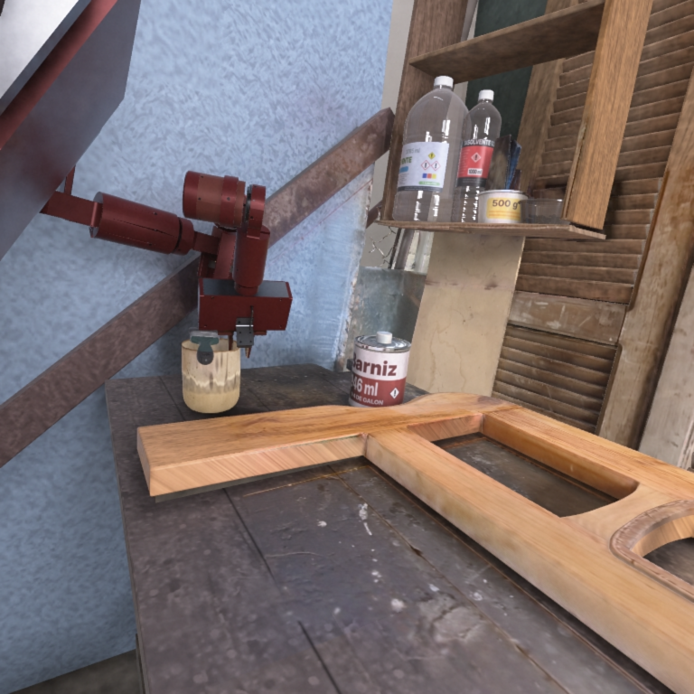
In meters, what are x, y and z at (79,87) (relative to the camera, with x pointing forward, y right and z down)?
(0.266, -0.162, -0.157)

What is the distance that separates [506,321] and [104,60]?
0.977 metres

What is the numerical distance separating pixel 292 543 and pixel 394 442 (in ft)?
0.665

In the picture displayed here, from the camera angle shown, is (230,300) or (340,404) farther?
(340,404)

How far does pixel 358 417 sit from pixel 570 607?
1.215 ft

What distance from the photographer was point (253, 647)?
0.335 meters

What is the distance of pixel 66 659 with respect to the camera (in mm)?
1042

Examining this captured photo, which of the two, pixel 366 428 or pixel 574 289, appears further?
pixel 574 289

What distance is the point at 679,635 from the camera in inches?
12.22

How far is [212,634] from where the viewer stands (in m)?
0.343

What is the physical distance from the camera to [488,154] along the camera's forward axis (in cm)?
93.1

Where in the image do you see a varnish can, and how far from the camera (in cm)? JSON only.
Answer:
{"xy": [375, 382], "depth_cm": 80.4}

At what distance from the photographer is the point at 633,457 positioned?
24.26 inches

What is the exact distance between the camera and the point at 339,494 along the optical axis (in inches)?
21.59

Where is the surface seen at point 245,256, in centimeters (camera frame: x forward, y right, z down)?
(62.2, -14.4, -12.9)

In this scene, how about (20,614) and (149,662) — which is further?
(20,614)

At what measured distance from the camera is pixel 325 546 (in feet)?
1.487

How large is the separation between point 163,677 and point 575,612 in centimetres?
32.3
